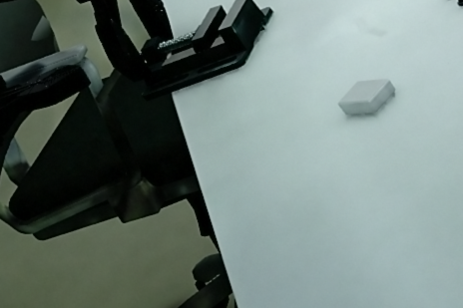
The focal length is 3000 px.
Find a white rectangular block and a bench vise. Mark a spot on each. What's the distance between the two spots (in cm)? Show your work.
White rectangular block: at (362, 91), depth ≈ 337.4 cm
Bench vise: at (227, 37), depth ≈ 371.3 cm
Offset across the image ≈ 15.1 cm
Depth offset = 371.3 - 337.4 = 33.9 cm
Straight-line distance = √(offset across the image² + depth offset²) = √(15.1² + 33.9²) = 37.1 cm
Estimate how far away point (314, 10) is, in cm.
372.8
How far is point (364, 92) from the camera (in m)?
3.368
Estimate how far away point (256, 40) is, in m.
3.748
